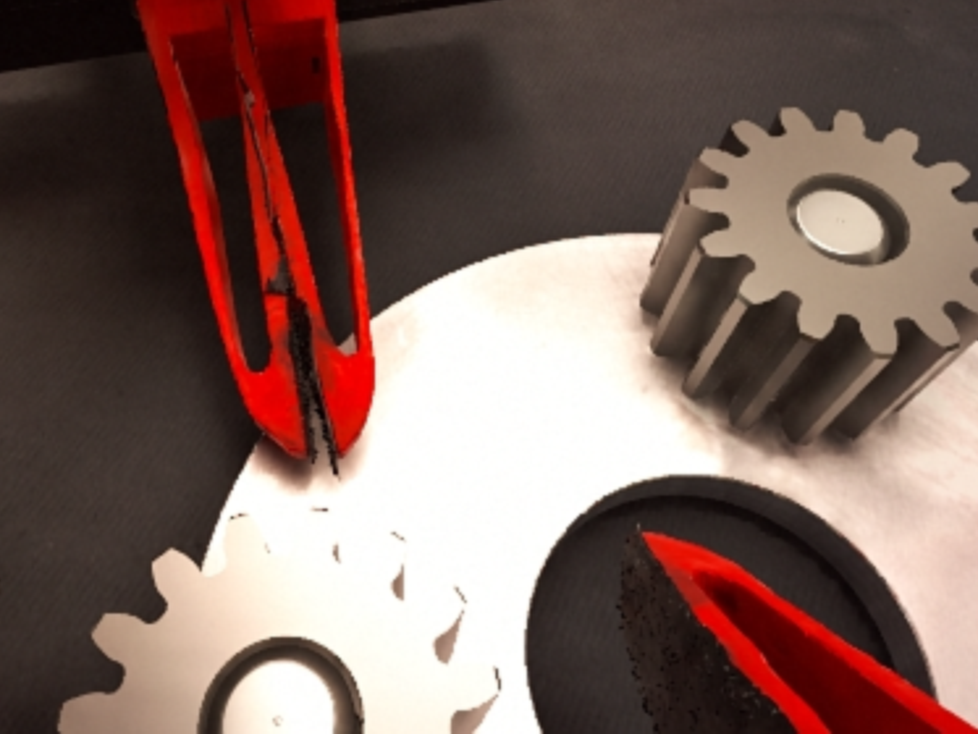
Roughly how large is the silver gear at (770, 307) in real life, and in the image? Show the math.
True size ~ 4.4 cm
Endpoints: (682, 388), (924, 168)
Apparent size = sqrt((924 - 682)**2 + (388 - 168)**2) = 327 px
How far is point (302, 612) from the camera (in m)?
0.086
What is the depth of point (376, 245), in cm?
15.5
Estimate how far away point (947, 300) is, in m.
0.107
